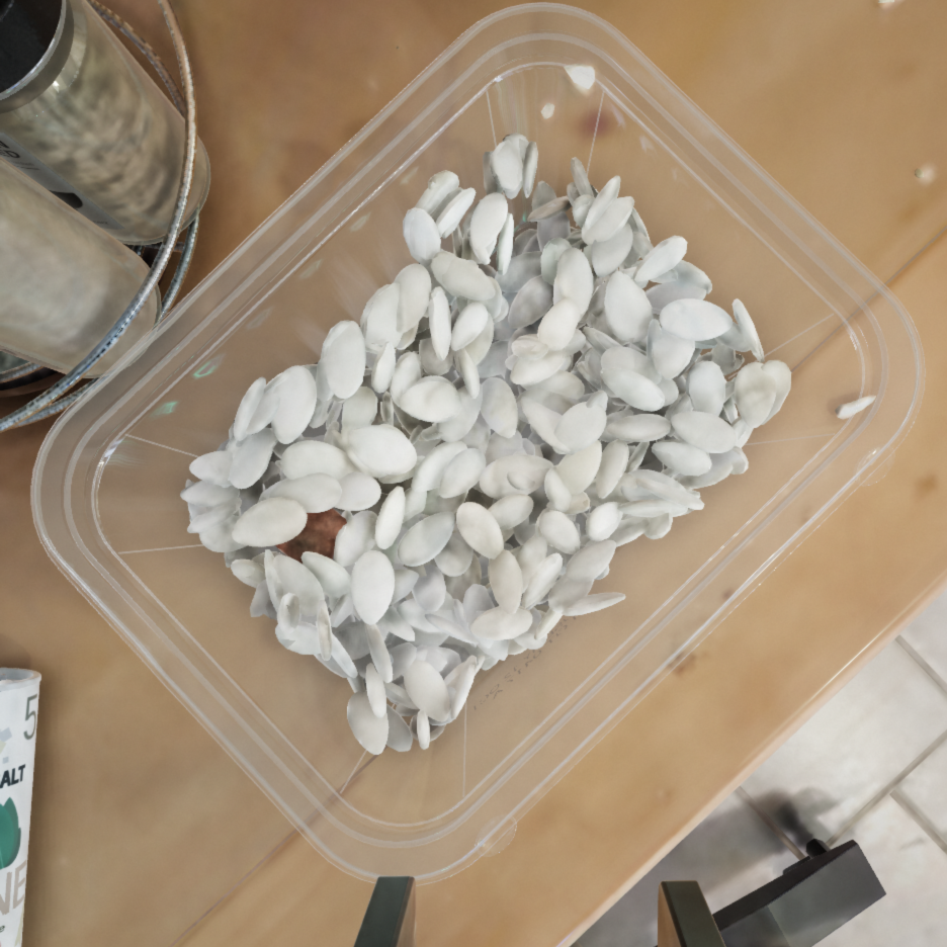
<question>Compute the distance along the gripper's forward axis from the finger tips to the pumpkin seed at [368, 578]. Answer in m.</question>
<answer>0.066 m</answer>
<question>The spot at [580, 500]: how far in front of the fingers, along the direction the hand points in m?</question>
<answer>0.070 m</answer>
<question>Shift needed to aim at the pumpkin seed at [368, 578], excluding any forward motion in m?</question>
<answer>left 0.044 m, up 0.060 m</answer>
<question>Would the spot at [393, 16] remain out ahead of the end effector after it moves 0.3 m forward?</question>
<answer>no</answer>
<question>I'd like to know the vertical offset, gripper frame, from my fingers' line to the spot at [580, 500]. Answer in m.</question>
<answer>up 0.081 m</answer>
